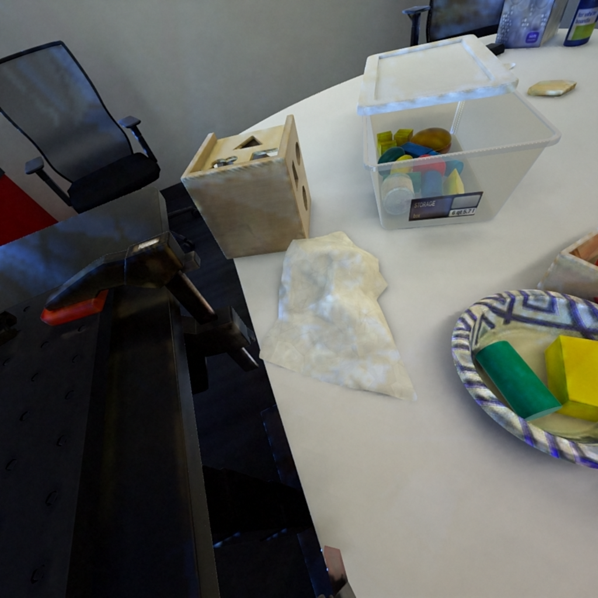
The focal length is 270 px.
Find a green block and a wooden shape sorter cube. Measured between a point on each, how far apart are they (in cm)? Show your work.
Green block: pixel (516, 383), depth ~ 22.4 cm
Wooden shape sorter cube: pixel (259, 191), depth ~ 36.2 cm
Gap across the image ~ 31.1 cm
Depth gap = 36.2 - 22.4 = 13.8 cm
Straight-line distance = sqrt(gap across the image**2 + depth gap**2) = sqrt(31.1**2 + 13.8**2) = 34.0 cm
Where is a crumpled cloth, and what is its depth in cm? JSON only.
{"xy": [324, 308], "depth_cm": 32.5}
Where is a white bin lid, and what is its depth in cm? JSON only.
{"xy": [479, 75], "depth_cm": 40.5}
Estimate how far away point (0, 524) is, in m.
0.118
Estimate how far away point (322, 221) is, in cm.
46.8
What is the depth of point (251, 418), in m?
1.046
